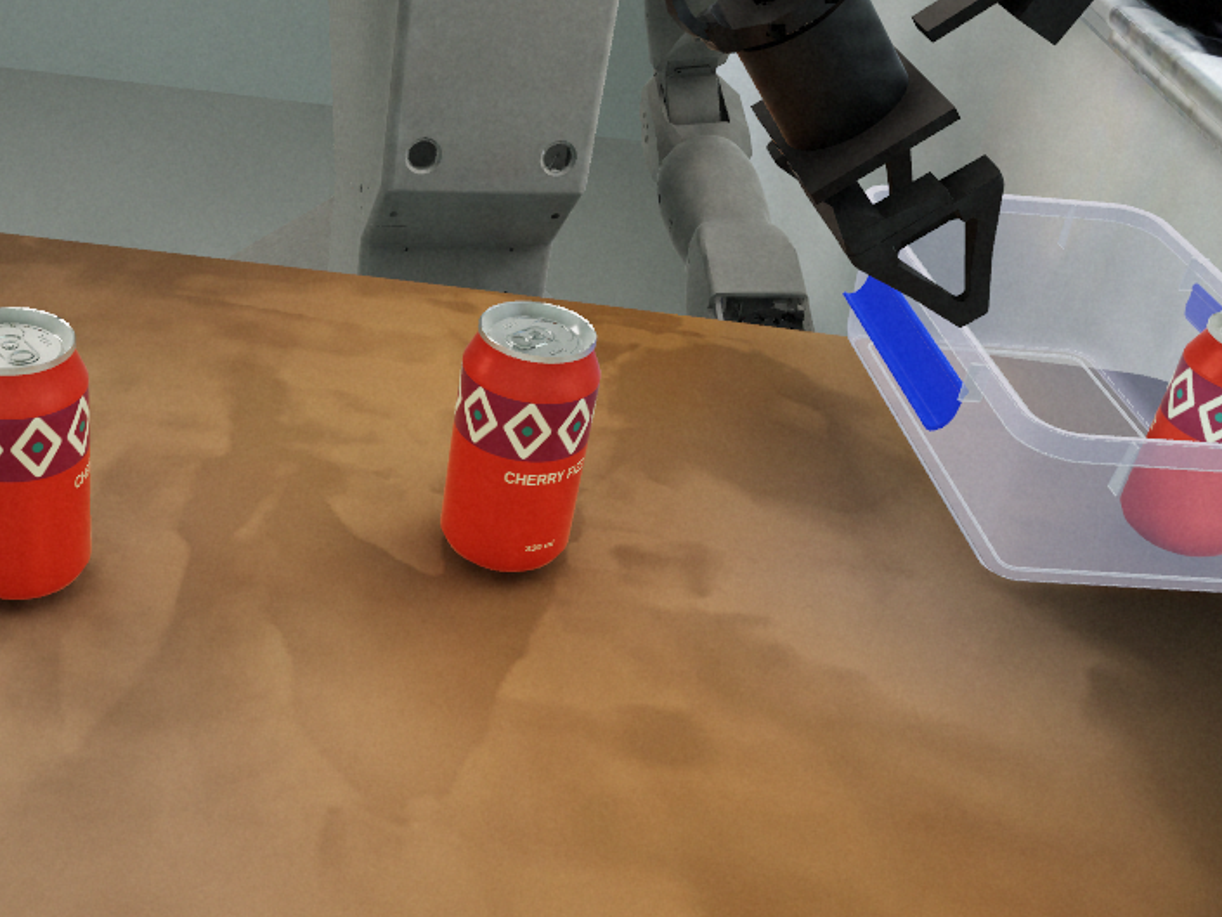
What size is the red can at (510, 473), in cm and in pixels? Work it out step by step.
Physical size ≈ 13.0 cm
Edges: (491, 570), (544, 303)
Size in the image = √((544 − 491)² + (570 − 303)²) = 272 px
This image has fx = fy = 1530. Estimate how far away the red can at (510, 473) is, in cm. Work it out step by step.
Depth = focal length × physical size / size in the image = 1530 × 13.0 / 272 = 73.1 cm
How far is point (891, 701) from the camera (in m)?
0.697
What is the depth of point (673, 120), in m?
1.647
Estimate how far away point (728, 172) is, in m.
1.519
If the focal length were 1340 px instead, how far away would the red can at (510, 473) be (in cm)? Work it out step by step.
Depth = focal length × physical size / size in the image = 1340 × 13.0 / 272 = 64.0 cm
